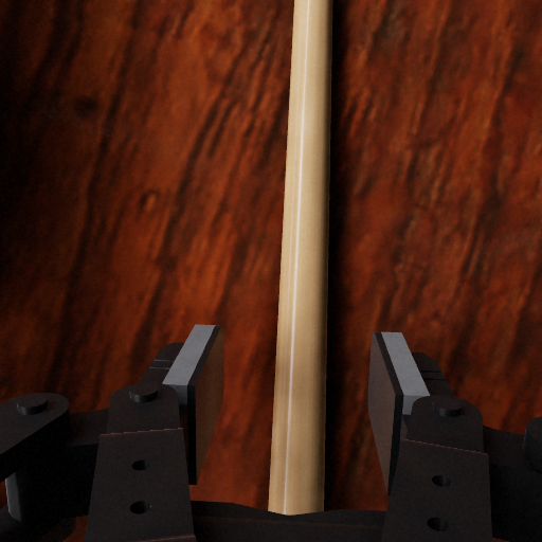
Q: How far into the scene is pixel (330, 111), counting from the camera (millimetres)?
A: 170 mm from the camera.
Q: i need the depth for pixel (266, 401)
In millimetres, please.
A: About 171 mm from the camera.
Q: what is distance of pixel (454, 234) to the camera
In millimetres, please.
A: Estimated at 172 mm.
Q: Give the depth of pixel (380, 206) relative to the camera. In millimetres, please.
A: It's roughly 173 mm from the lens.
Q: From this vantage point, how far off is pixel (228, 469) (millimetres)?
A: Depth: 171 mm.
